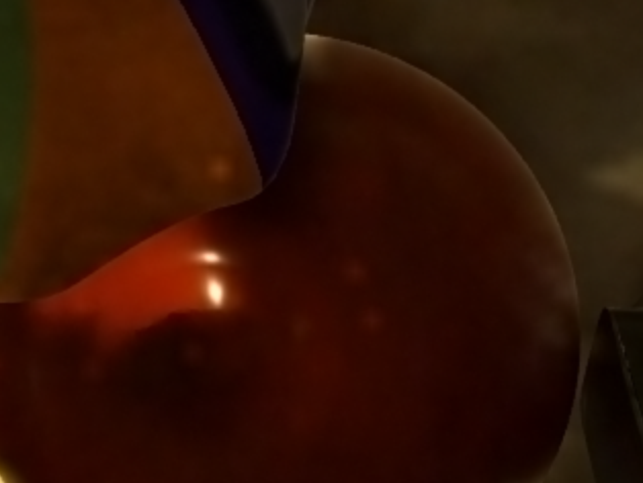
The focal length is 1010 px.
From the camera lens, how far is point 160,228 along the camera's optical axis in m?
0.07

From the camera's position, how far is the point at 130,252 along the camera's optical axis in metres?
0.10

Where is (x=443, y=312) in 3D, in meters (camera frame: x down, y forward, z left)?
(0.007, 0.101, -0.012)

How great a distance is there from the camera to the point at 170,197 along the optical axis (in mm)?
70

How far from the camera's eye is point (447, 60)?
152mm

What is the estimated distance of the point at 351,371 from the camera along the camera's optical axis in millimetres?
99

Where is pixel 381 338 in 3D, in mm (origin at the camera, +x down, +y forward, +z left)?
(9, 99, -6)

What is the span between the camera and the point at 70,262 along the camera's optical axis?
7.2 centimetres

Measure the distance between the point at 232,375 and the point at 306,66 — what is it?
0.114ft

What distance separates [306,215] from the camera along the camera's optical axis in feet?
0.33

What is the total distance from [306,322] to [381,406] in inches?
0.43

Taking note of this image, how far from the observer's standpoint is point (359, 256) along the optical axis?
10.0 centimetres

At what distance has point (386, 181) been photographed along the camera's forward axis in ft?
0.34

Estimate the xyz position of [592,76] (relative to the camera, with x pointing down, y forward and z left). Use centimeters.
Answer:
(-2.5, 15.1, -4.1)
